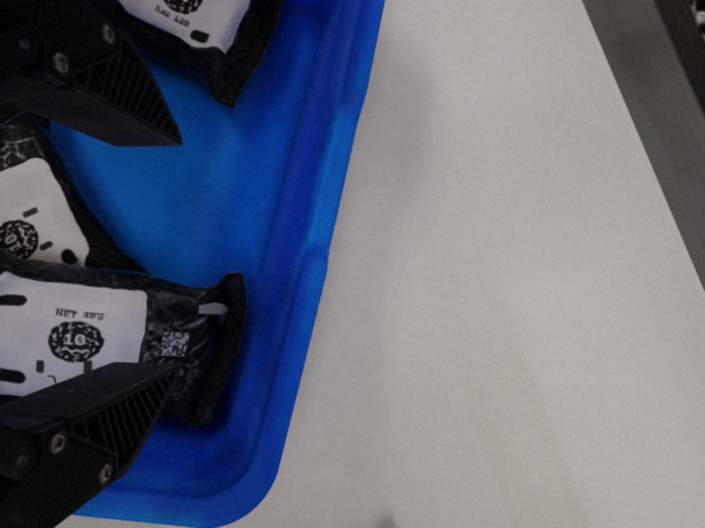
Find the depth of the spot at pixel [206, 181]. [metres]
The camera is 0.290 metres from the spot at pixel [206, 181].

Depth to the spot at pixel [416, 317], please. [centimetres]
Roughly 30.9 centimetres from the viewpoint.

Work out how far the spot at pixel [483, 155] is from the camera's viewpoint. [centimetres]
Its depth is about 34.1 centimetres.

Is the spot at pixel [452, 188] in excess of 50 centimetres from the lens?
No

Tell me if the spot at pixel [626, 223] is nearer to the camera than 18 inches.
Yes

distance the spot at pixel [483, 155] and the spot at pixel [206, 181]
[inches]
I get 7.4 inches.

